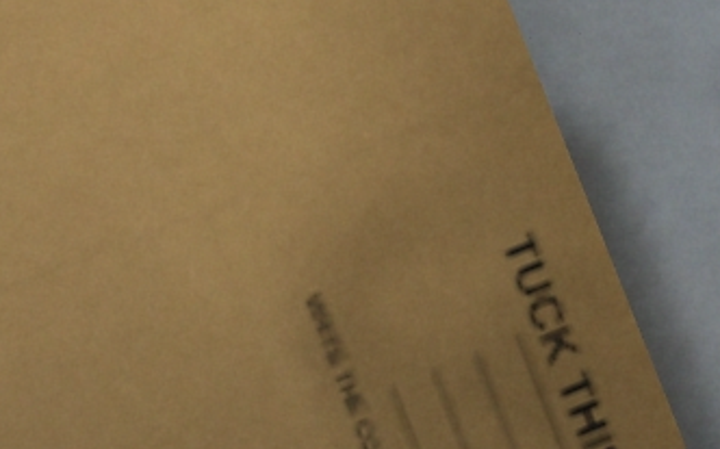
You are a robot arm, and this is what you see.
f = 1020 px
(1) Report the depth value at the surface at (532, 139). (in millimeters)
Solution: Estimated at 153 mm.
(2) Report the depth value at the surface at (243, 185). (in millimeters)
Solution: Estimated at 152 mm.
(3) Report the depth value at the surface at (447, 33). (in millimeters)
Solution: Estimated at 154 mm.
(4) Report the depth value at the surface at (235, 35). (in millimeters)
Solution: Estimated at 153 mm.
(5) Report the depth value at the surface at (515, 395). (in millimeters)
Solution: Estimated at 151 mm.
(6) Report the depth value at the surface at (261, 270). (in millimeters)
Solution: Estimated at 151 mm.
